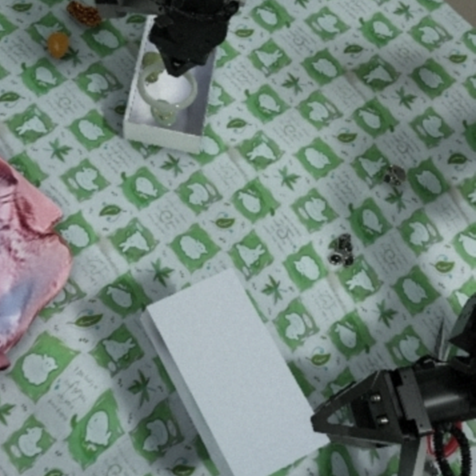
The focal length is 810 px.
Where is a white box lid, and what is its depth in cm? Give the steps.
Pixel: (224, 388)
Endpoints: (187, 288), (280, 469)
Apparent span = √((280 - 187)² + (469 - 288)²) = 203 px
True span ≈ 18.7 cm
Distance = focal length × true span / apparent span = 810 × 18.7 / 203 = 74.6 cm
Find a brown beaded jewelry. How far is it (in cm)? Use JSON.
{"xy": [83, 14], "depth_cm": 103.6}
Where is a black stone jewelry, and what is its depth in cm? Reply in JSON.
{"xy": [338, 258], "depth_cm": 94.7}
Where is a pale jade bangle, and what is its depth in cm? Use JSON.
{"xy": [192, 96], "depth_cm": 91.8}
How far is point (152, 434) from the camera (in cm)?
86.7
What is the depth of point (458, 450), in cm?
88.2
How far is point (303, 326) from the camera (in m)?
0.921
